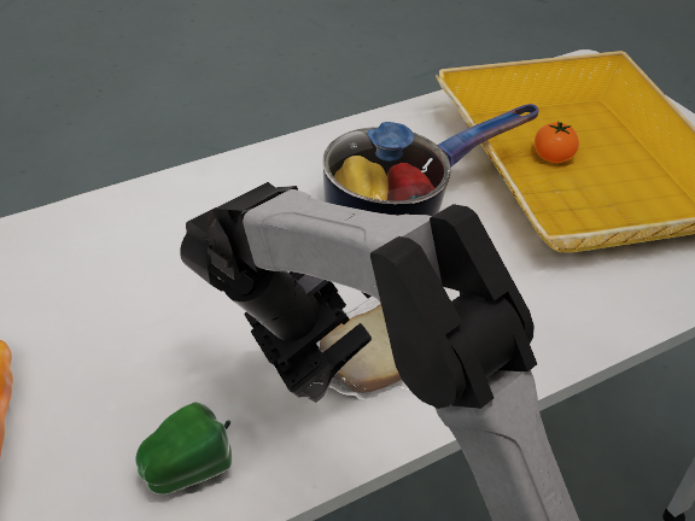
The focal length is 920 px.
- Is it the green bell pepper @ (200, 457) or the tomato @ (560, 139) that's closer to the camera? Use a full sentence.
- Of the green bell pepper @ (200, 457) and the tomato @ (560, 139), the camera is closer to the green bell pepper.
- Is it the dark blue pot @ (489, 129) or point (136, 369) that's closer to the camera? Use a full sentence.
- Of the dark blue pot @ (489, 129) and point (136, 369), the camera is closer to point (136, 369).
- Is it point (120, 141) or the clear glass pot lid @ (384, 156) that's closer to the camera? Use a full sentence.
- Of point (120, 141) and the clear glass pot lid @ (384, 156), the camera is closer to the clear glass pot lid @ (384, 156).
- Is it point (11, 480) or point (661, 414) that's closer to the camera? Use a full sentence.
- Of point (11, 480) and point (661, 414), the camera is closer to point (11, 480).
